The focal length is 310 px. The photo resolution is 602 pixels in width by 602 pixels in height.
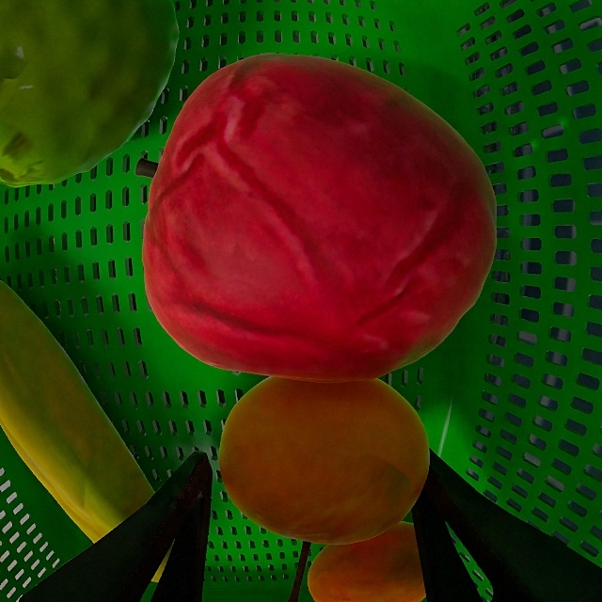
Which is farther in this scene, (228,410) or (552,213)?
(228,410)

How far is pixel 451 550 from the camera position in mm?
66

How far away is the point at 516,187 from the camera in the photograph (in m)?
0.075

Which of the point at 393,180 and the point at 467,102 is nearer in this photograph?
the point at 393,180

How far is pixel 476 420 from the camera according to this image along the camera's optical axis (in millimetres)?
99

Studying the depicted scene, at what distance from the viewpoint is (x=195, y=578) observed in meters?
0.063

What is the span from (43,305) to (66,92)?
83 mm

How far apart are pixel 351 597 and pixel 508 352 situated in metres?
0.107

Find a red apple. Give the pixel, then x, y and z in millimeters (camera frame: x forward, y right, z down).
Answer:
[290, 212], at (34, -1, -10)

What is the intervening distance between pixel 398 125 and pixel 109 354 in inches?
4.22

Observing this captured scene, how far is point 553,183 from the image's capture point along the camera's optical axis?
0.126 m

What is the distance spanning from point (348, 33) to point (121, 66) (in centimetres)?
8.7

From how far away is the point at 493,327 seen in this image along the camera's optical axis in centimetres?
9.2

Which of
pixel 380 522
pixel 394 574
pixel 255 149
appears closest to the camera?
pixel 255 149

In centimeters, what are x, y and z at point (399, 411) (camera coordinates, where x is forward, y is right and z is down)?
(6.6, 2.3, 2.5)

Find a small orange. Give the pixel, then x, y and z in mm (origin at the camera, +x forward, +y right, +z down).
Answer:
(369, 454), at (58, 14, 32)

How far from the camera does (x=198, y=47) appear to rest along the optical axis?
0.081 metres

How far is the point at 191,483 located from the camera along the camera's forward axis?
0.073 metres

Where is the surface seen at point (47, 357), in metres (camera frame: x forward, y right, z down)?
(0.074, -0.079, 0.018)
